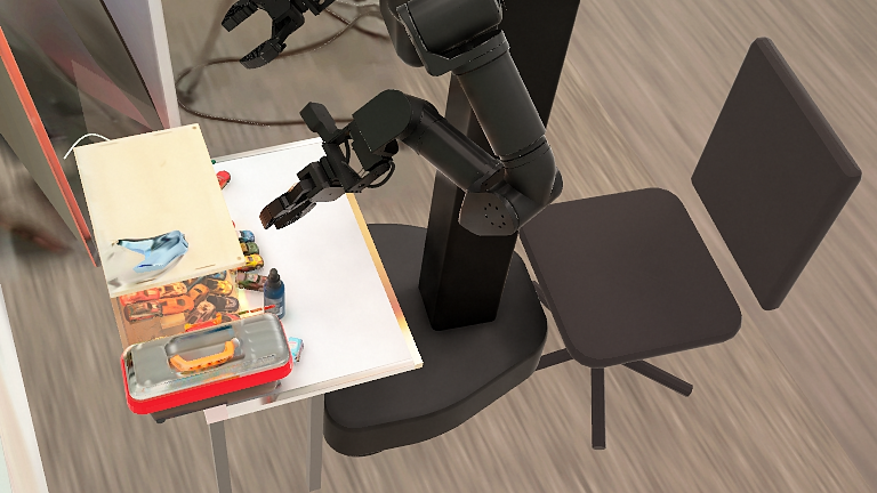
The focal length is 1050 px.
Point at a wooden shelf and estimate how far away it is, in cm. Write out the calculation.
Location: (134, 190)
Endpoints: (87, 207), (215, 175)
Size in the image = √((215 - 87)² + (207 - 175)²) = 132 px
True size ≈ 22.2 cm
Distance = focal length × true size / size in the image = 1050 × 22.2 / 132 = 176.6 cm
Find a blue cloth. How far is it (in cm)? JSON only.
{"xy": [173, 247], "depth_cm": 172.6}
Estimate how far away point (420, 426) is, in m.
2.420
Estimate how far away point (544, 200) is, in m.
1.615
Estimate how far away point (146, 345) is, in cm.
176.8
